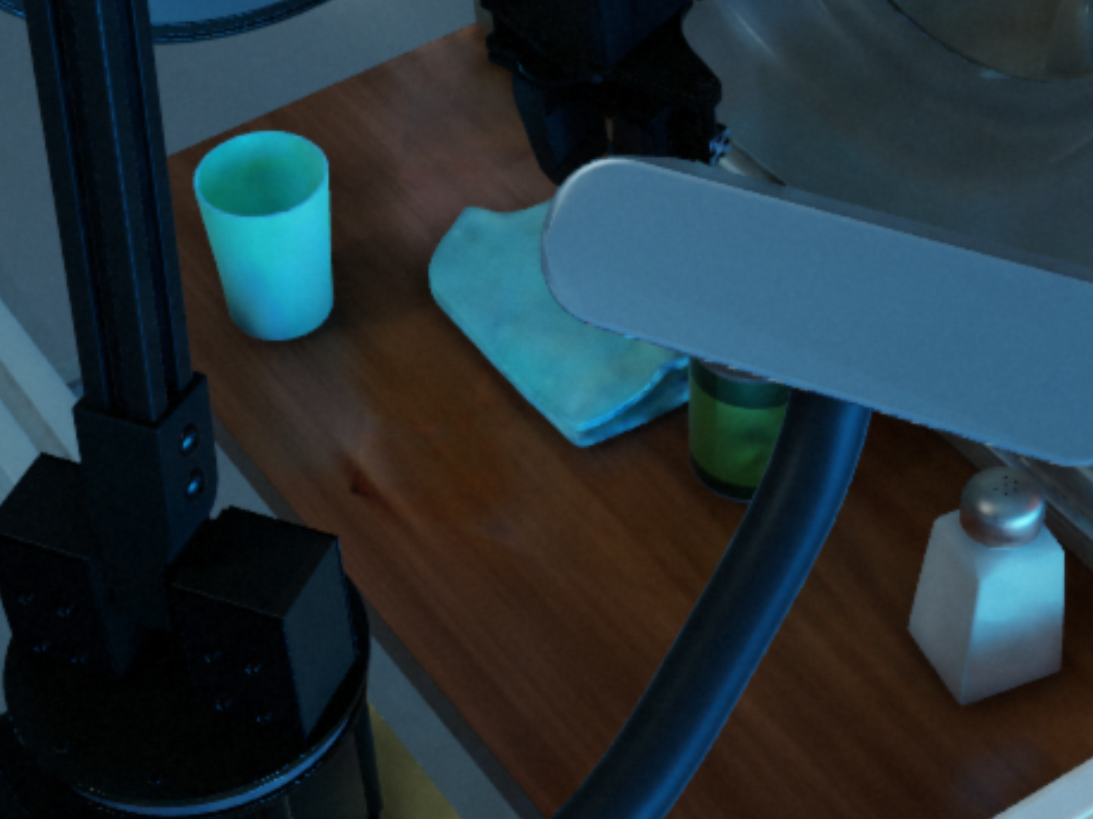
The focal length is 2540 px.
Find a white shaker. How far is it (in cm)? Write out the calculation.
Pixel: (972, 553)
Opposite edges: (916, 585), (1063, 585)
Apparent size = 1063 - 916 = 147 px
Physical size ~ 4.6 cm
Depth = focal length * physical size / apparent size = 2540 * 4.6 / 147 = 79.5 cm
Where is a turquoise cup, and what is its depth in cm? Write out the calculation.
Pixel: (244, 194)
Opposite edges: (258, 131), (267, 340)
Apparent size = sqrt((267 - 258)**2 + (340 - 131)**2) = 209 px
Physical size ~ 7.7 cm
Depth = focal length * physical size / apparent size = 2540 * 7.7 / 209 = 93.6 cm
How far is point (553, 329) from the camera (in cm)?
92.4
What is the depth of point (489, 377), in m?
0.925
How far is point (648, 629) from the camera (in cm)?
83.8
